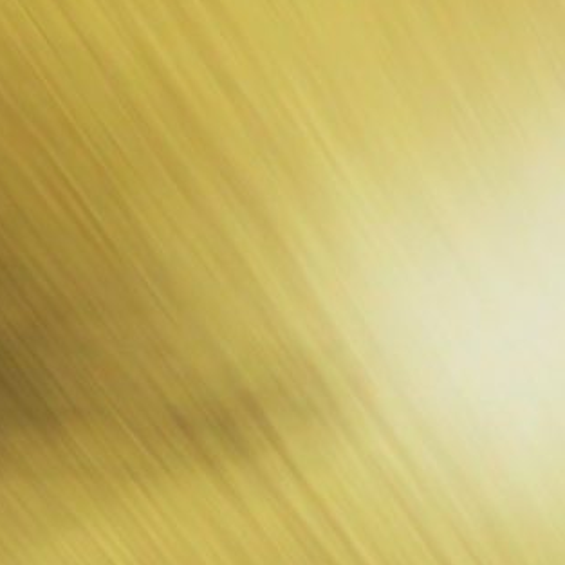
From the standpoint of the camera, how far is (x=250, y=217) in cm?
14.1

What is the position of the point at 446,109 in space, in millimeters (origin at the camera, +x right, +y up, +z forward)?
(27, 28, 141)

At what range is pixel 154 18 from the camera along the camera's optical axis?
0.14m

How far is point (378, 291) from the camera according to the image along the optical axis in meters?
0.14

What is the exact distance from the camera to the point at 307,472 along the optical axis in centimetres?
14.8

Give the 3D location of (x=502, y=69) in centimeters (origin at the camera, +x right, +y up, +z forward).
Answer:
(3.5, 3.4, 14.1)

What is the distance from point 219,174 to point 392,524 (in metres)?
0.07

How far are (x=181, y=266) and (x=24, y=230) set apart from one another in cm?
2.7

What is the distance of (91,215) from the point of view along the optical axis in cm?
13.9

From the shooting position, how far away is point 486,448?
0.15m

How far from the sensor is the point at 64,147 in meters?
0.14

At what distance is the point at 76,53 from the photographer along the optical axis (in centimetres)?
13.5

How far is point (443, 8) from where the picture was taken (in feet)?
0.46

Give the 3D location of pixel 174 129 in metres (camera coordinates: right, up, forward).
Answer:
(-0.018, 0.024, 0.138)
